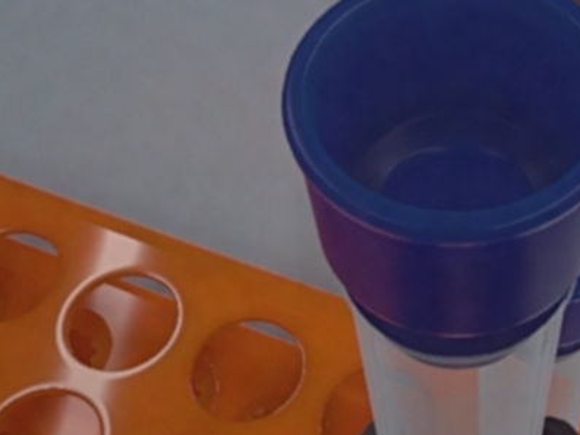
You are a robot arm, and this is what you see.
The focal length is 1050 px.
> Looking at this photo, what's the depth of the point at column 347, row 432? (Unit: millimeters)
184 mm
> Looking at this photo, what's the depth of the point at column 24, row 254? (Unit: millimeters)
216 mm
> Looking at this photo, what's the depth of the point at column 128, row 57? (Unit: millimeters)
268 mm
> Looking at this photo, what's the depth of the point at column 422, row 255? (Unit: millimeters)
46 mm
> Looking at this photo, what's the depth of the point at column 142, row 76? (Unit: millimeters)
263 mm
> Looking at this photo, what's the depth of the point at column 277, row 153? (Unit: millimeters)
245 mm
